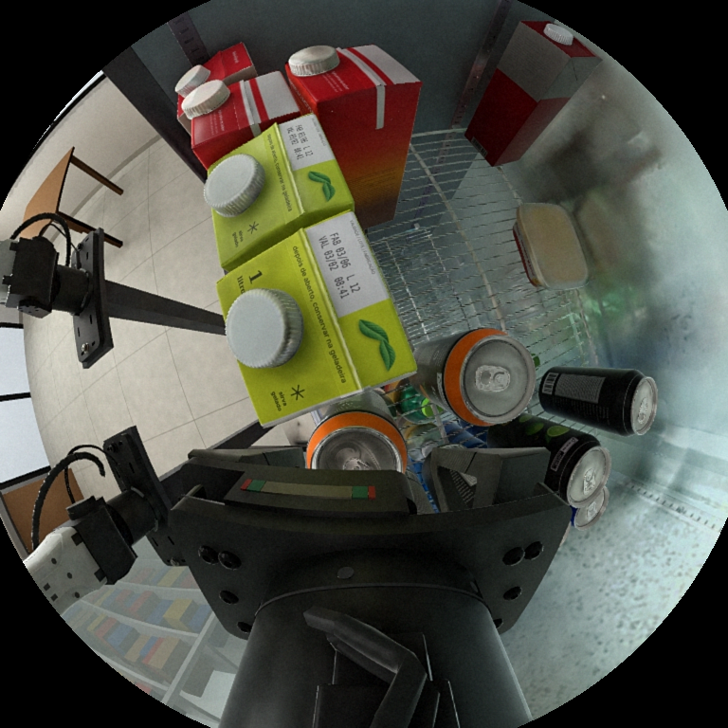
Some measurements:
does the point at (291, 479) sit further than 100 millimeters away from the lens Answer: No
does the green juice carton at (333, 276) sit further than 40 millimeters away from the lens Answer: Yes
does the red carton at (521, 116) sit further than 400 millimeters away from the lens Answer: No
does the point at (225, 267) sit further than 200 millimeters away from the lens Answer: No
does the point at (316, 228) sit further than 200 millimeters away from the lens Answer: No
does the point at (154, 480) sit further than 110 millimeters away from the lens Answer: Yes
